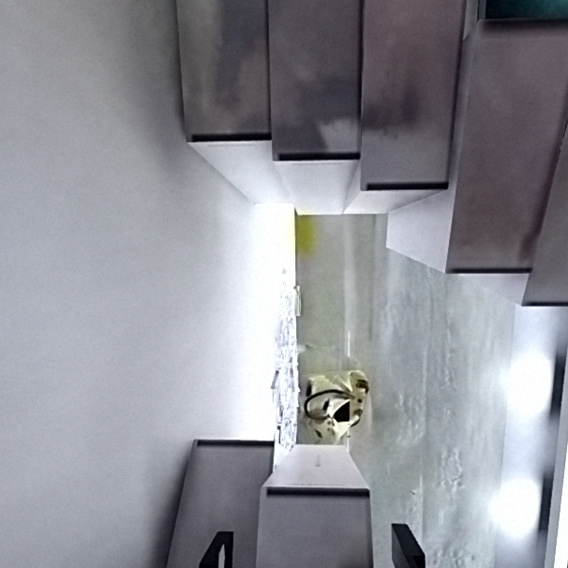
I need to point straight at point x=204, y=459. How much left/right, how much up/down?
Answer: Left: 6.3 centimetres, up: 2.1 centimetres.
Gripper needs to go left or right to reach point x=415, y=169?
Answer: Right.
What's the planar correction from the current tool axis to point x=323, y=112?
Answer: Right: 0.6 centimetres, up: 21.4 centimetres.
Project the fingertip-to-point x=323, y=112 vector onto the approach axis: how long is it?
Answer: 0.6 centimetres.
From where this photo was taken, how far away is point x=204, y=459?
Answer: 16.5 centimetres.
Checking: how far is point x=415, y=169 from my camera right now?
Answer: 15.8 centimetres.
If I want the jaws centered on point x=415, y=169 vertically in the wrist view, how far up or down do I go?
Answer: Up: 18.5 centimetres.
